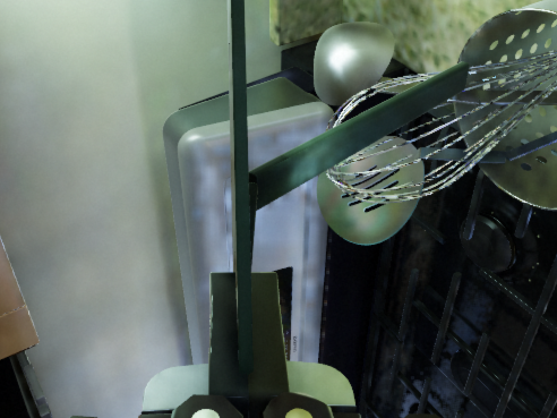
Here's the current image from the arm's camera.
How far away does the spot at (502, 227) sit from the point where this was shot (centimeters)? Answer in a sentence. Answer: Measured from the camera, the spot at (502, 227) is 70.6 centimeters away.
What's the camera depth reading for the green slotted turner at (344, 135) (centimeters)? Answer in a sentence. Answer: From where the picture was taken, the green slotted turner at (344, 135) is about 27.0 centimeters away.
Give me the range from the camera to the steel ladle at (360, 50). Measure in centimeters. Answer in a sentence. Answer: Relative to the camera, the steel ladle at (360, 50) sits at a depth of 41.8 centimeters.
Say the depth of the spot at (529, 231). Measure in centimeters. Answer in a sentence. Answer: The spot at (529, 231) is at a depth of 68.8 centimeters.
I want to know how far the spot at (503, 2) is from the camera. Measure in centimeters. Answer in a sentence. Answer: In this image, the depth of the spot at (503, 2) is roughly 57.4 centimeters.
